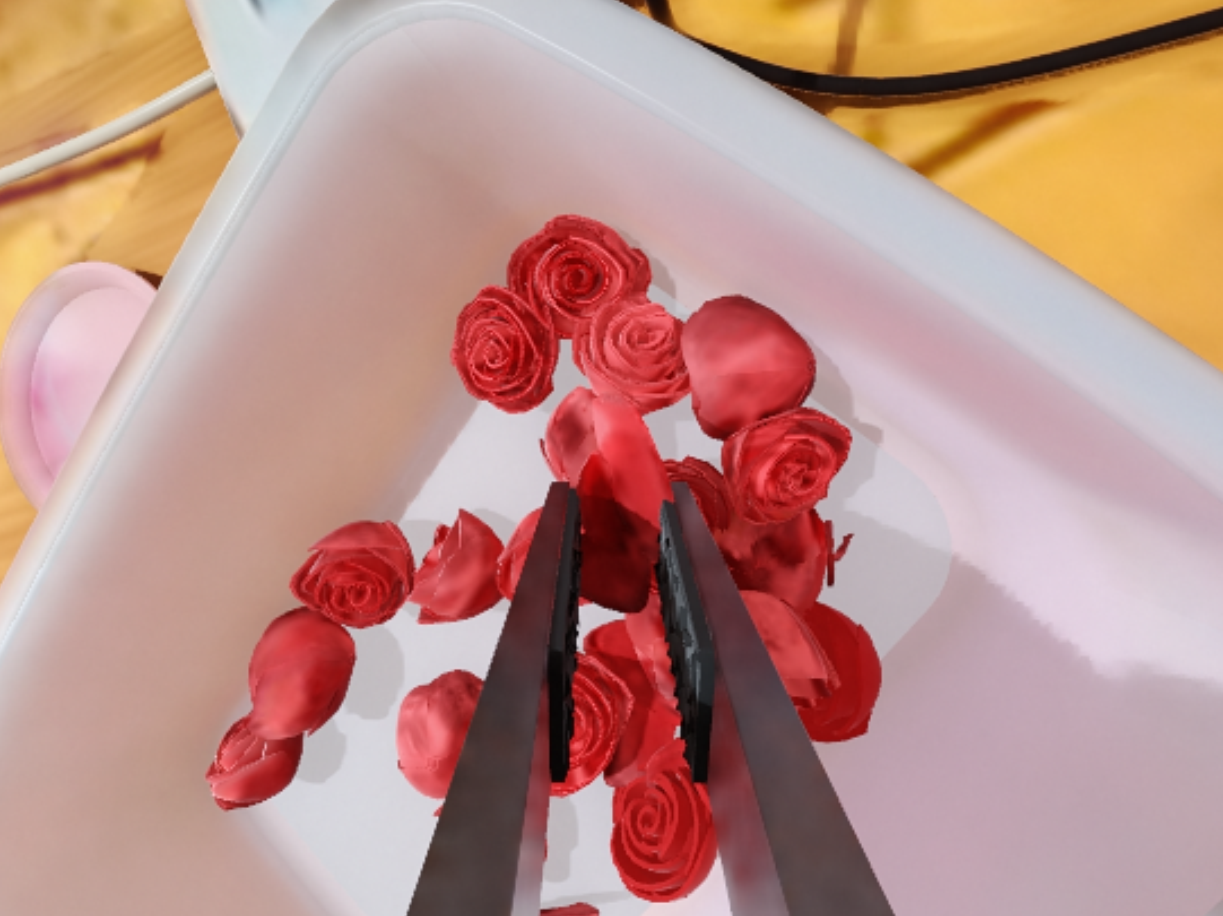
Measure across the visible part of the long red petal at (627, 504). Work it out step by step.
Physical size ≈ 1.8 cm
Edges: (579, 495), (660, 511)
Apparent size = √((660 - 579)² + (511 - 495)²) = 83 px
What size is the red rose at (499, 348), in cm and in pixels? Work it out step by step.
Physical size ≈ 3.0 cm
Edges: (454, 339), (558, 360)
Apparent size = √((558 - 454)² + (360 - 339)²) = 106 px
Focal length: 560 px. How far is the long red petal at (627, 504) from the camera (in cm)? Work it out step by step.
Distance = focal length × physical size / apparent size = 560 × 1.8 / 83 = 12.1 cm
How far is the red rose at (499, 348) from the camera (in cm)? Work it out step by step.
Distance = focal length × physical size / apparent size = 560 × 3.0 / 106 = 15.8 cm
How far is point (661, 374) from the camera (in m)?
0.14
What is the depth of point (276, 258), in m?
0.12
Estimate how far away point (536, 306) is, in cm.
14.6
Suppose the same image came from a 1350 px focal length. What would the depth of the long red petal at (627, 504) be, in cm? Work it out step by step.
Distance = focal length × physical size / apparent size = 1350 × 1.8 / 83 = 29.3 cm
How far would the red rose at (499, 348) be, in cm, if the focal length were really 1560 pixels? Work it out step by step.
Distance = focal length × physical size / apparent size = 1560 × 3.0 / 106 = 44.2 cm
